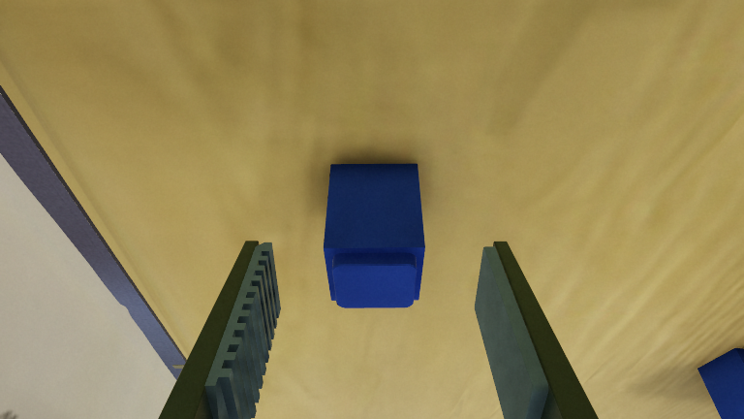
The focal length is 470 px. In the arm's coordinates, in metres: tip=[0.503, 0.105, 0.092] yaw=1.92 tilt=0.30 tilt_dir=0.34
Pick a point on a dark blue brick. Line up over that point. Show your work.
Dark blue brick: at (387, 244)
Where the gripper would land: (375, 151)
Offset right in the picture ~ 0.003 m
Offset up in the picture ~ -0.005 m
Picture right, in the arm's axes = (cos(yaw), sin(yaw)) = (cos(1.92), sin(1.92)) = (-0.342, 0.940)
Picture up, in the arm's axes = (-sin(yaw), cos(yaw)) = (-0.940, -0.342)
Move = offset right * picture right + offset up * picture up = 0.003 * (-0.342, 0.940) + (-0.005) * (-0.940, -0.342) = (0.004, 0.005) m
Goal = tip + move = (0.503, 0.105) + (0.004, 0.005) = (0.507, 0.110) m
Distance to move = sqrt(0.004**2 + 0.005**2) = 0.006 m
Lined up to begin with (within 0.02 m)? 0.006 < 0.02, so yes
